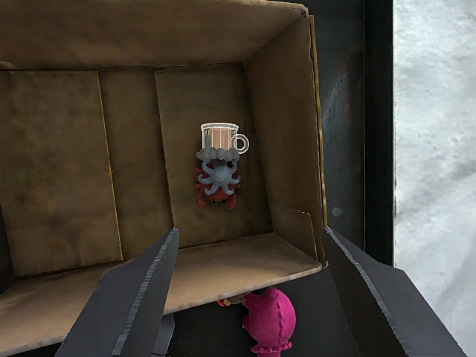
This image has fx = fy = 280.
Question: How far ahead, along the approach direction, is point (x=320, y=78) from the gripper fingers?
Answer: 17.6 cm

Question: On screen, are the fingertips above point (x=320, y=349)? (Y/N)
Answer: Y

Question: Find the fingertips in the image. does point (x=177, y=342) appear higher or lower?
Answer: lower

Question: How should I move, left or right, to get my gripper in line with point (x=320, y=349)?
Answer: right

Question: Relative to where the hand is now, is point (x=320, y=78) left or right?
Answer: right

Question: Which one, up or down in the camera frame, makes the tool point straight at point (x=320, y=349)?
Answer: down

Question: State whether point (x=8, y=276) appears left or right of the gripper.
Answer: left

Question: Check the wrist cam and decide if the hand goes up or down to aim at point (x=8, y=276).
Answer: down

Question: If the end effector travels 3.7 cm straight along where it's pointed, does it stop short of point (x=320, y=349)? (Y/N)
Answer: Y

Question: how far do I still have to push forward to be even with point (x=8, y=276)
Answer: 4.1 cm

